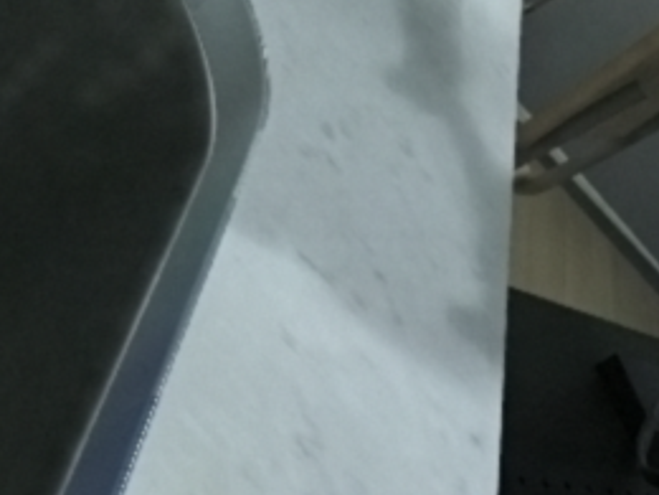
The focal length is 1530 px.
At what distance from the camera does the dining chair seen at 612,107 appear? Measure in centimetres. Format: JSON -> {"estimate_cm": 157.6}
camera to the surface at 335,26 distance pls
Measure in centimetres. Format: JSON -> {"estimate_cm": 45.2}
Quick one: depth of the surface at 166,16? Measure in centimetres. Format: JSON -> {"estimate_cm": 42.5}
